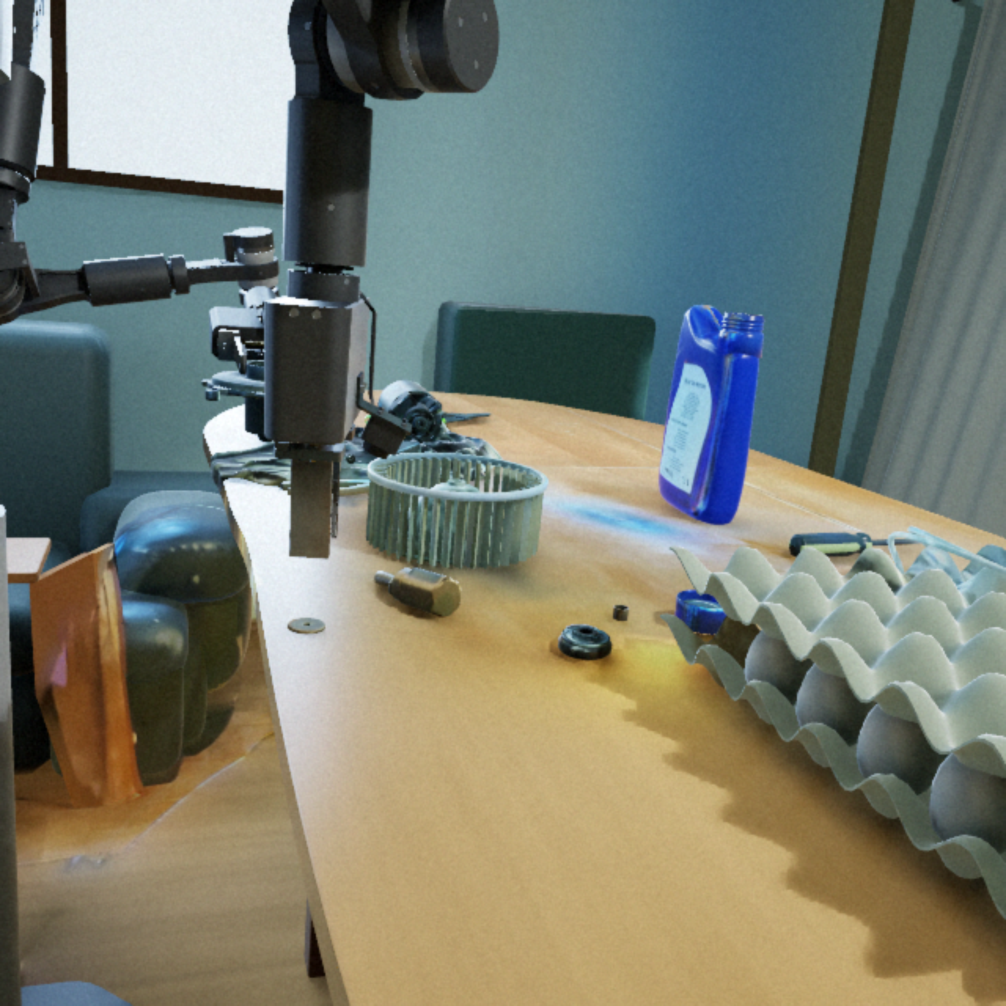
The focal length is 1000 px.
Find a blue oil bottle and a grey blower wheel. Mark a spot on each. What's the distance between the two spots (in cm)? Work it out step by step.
Blue oil bottle: at (701, 445), depth ≈ 98.9 cm
Grey blower wheel: at (445, 517), depth ≈ 77.9 cm
Gap in the image plane ≈ 25.0 cm
Depth gap = 98.9 - 77.9 = 21.0 cm
Total distance = √(gap in the image plane² + depth gap²) = √(25.0² + 21.0²) = 32.6 cm
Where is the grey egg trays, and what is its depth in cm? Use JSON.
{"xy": [860, 664], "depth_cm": 46.7}
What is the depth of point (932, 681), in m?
0.47
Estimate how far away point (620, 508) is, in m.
1.04
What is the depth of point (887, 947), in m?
0.38
